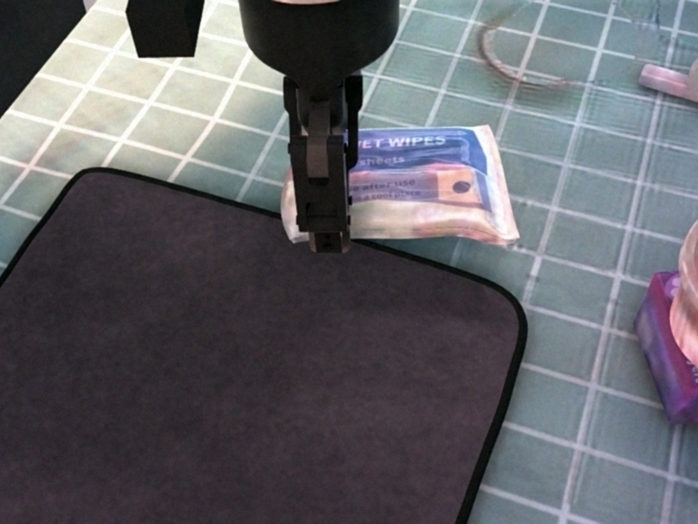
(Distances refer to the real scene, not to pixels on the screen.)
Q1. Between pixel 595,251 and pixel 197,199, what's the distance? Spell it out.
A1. Two hundred fifty-one millimetres

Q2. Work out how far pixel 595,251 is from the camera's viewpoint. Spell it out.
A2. Five hundred seventy-seven millimetres

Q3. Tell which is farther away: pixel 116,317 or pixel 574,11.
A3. Pixel 574,11

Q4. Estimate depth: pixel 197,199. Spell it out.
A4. Five hundred ninety-seven millimetres

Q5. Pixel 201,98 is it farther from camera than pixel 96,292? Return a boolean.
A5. True

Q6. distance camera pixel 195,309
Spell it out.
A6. Five hundred forty-seven millimetres

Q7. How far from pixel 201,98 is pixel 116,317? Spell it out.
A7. One hundred eighty-eight millimetres

